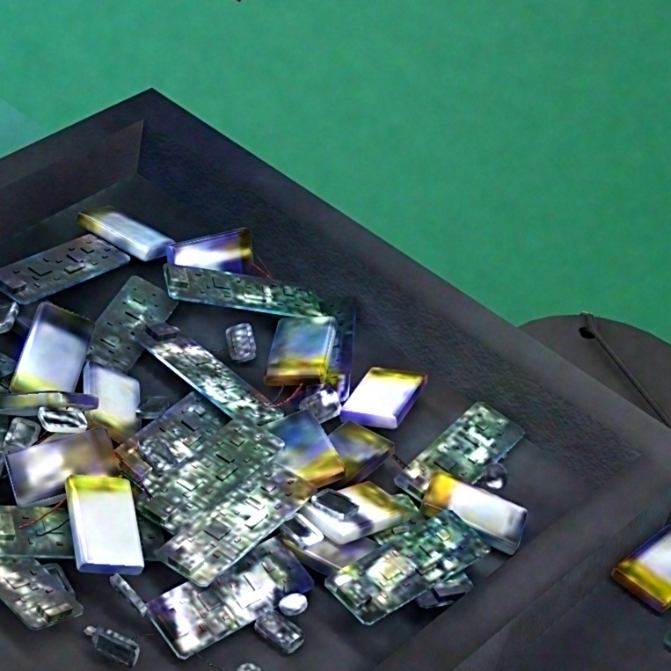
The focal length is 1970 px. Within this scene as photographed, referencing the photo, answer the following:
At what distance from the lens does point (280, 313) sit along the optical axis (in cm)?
63.2

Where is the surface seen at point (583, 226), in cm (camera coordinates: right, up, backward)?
(24.7, 10.8, -195.7)

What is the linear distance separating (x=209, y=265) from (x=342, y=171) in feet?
4.335

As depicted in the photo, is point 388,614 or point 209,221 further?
point 209,221

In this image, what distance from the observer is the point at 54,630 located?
527mm

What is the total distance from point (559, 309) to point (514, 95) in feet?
1.209

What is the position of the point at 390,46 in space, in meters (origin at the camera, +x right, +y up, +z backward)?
(0.060, 0.318, -2.161)

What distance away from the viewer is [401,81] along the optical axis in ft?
6.918

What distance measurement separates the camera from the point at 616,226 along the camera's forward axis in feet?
6.456

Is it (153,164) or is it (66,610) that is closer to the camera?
(66,610)

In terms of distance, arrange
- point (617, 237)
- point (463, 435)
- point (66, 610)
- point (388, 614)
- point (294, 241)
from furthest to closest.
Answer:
1. point (617, 237)
2. point (294, 241)
3. point (463, 435)
4. point (388, 614)
5. point (66, 610)

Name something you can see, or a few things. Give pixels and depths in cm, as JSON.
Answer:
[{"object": "board", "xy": [224, 544], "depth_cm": 54.4}]

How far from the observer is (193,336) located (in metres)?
0.631

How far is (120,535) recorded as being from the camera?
53.2cm

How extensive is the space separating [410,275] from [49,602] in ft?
0.592

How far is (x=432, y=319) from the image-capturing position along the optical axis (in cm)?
62.7

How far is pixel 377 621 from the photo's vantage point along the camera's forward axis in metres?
0.550

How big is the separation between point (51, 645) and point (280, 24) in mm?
1687
